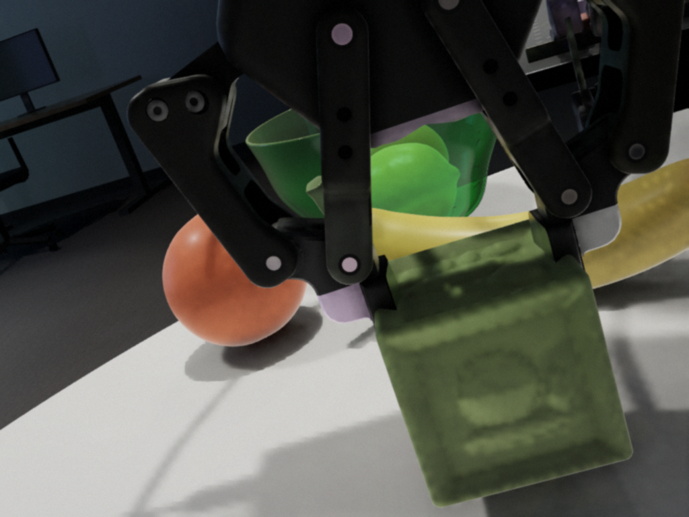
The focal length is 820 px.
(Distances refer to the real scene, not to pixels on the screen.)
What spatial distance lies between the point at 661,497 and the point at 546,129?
0.104 metres

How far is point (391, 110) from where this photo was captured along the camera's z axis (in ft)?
0.657

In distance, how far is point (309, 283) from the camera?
21.8 cm

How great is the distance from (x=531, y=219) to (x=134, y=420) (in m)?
0.225

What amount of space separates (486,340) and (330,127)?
0.214ft

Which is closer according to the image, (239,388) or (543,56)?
(239,388)

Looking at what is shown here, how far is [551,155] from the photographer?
0.199 metres

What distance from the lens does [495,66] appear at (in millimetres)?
189

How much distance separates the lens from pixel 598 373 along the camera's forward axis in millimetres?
204

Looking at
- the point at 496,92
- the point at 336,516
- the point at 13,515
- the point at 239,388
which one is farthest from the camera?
the point at 239,388

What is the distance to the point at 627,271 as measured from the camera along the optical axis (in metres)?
0.322

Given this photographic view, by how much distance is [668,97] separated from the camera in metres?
0.195

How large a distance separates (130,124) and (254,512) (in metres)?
0.141

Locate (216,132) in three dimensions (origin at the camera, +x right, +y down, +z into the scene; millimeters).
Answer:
(-31, -31, 201)

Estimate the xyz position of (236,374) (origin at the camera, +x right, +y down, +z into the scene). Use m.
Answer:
(-0.051, 0.054, 0.384)

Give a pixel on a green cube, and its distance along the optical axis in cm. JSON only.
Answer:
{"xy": [469, 412], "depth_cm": 21.0}

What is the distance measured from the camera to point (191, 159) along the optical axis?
7.95 inches

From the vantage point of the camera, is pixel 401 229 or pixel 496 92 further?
pixel 401 229
